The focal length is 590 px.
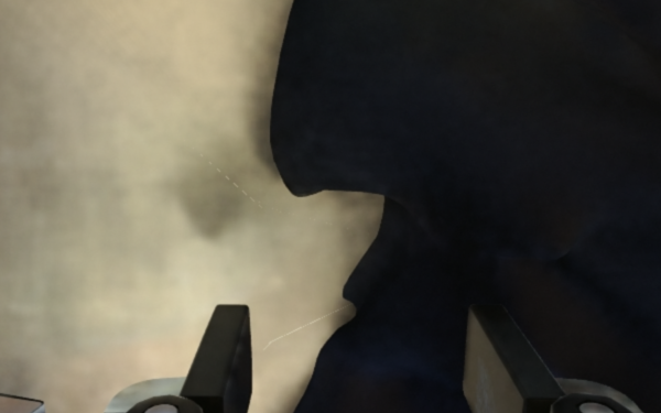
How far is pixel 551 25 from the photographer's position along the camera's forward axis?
0.486 ft

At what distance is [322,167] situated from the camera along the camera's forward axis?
0.548ft

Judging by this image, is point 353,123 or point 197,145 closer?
point 353,123

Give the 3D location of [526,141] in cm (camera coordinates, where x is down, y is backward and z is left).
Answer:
(-1.4, -13.2, -4.3)

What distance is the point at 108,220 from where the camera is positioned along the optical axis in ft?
0.651

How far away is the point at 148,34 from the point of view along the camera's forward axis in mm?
191

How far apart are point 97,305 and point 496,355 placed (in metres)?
0.148

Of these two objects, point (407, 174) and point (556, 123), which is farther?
point (407, 174)

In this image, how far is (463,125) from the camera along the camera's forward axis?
13.6 cm

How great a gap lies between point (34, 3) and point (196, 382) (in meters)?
0.145

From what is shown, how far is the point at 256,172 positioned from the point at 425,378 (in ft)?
0.318

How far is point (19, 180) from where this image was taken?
0.633 feet

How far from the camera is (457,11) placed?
0.148 metres

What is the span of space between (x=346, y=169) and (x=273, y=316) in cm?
7.9

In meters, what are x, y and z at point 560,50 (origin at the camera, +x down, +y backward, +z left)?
(-0.038, -0.144, -0.055)

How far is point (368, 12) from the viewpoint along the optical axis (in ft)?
0.496

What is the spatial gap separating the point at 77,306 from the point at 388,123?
0.128m

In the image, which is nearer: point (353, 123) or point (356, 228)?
point (353, 123)

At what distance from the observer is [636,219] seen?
0.418 ft

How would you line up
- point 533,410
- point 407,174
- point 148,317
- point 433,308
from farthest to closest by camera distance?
point 148,317, point 433,308, point 407,174, point 533,410

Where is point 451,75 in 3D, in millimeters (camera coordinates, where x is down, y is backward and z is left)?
(-30, -137, -28)

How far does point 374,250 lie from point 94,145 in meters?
0.104

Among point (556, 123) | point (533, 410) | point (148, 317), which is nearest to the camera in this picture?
point (533, 410)
